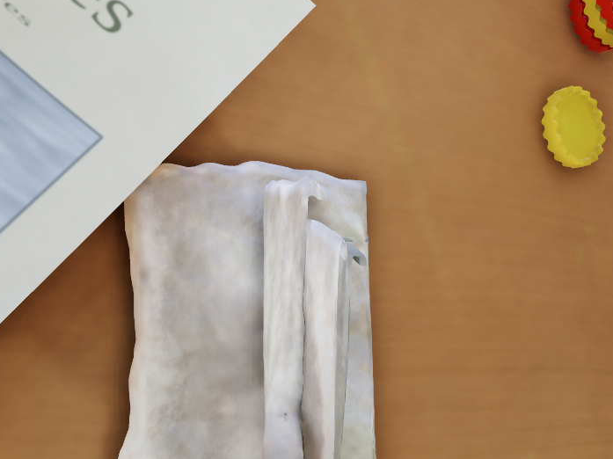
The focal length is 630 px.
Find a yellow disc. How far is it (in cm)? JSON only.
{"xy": [567, 106], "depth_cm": 25.1}
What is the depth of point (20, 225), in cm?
10.9
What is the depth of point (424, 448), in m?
0.207
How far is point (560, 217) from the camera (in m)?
0.251
